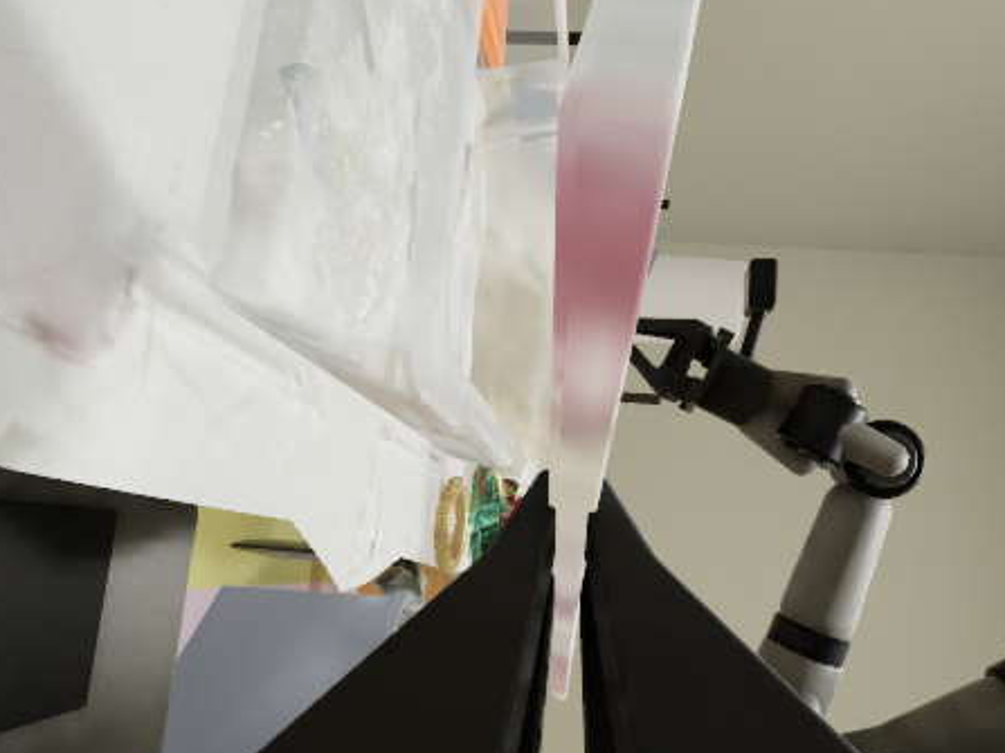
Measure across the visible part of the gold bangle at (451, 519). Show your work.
True size ≈ 10.0 cm
Opposite edges: (447, 574), (455, 476)
Apparent size = √((455 - 447)² + (574 - 476)²) = 98 px
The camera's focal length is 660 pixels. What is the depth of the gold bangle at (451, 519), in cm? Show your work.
Depth = focal length · true size / apparent size = 660 · 10.0 / 98 = 67.3 cm
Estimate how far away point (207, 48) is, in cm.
25.1
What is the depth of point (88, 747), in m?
0.504
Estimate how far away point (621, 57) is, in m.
0.062
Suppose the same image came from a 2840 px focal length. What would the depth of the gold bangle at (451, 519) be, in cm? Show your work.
Depth = focal length · true size / apparent size = 2840 · 10.0 / 98 = 289.8 cm
